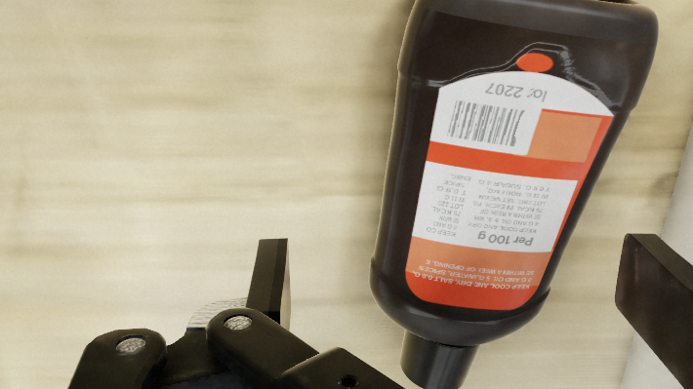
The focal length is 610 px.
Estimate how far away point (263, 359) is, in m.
0.100
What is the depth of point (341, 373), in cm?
9.0
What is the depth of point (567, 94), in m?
0.190
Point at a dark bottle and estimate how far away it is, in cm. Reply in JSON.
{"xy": [553, 95], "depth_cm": 19.0}
